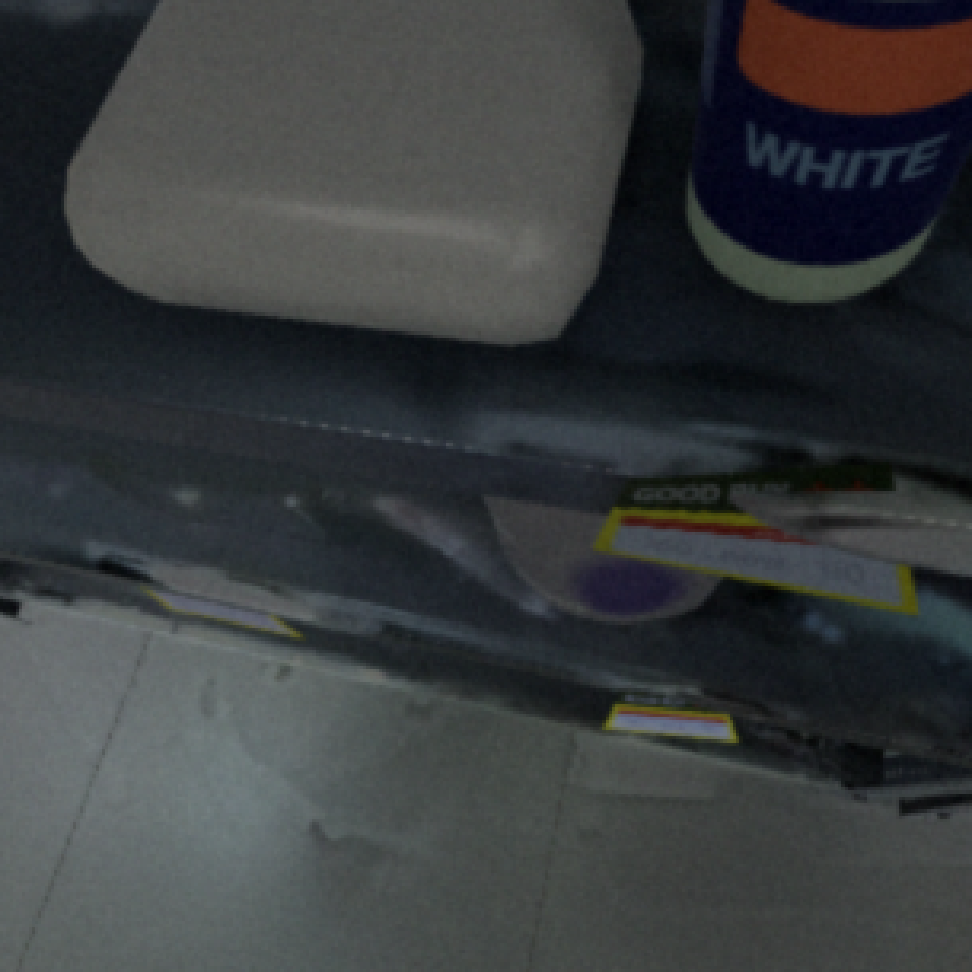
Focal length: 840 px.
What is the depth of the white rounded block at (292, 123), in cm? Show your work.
Real size: about 15.0 cm
Edges: (105, 100), (621, 164)
Size in the image = sqrt((621 - 105)^2 + (164 - 100)^2) = 520 px
Distance = focal length * real size / size in the image = 840 * 15.0 / 520 = 24.2 cm
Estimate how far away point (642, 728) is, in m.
0.618
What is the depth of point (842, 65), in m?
0.167
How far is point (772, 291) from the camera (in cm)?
23.5
